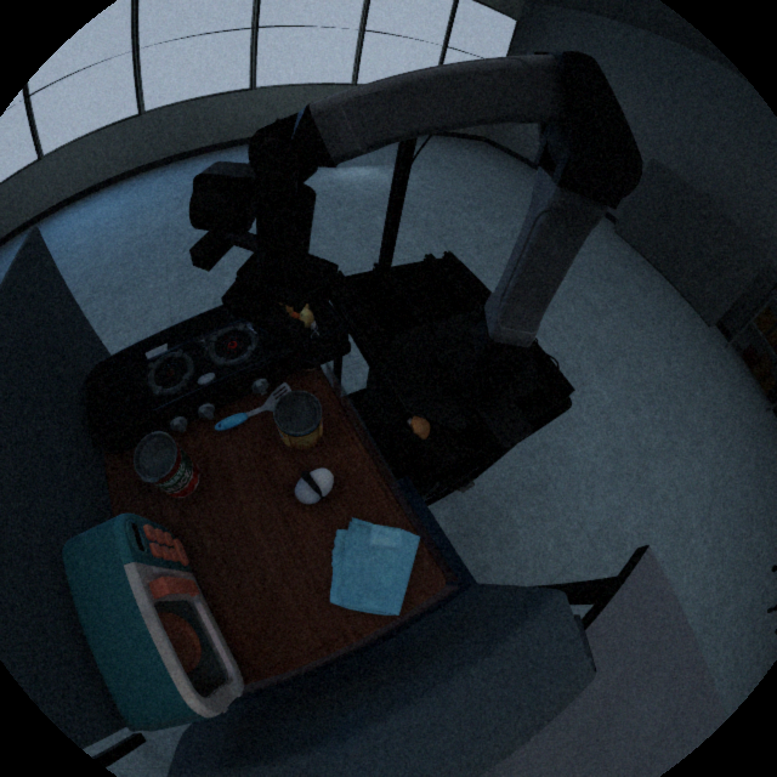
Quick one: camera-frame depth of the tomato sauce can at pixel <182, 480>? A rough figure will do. Its depth is about 14 inches.
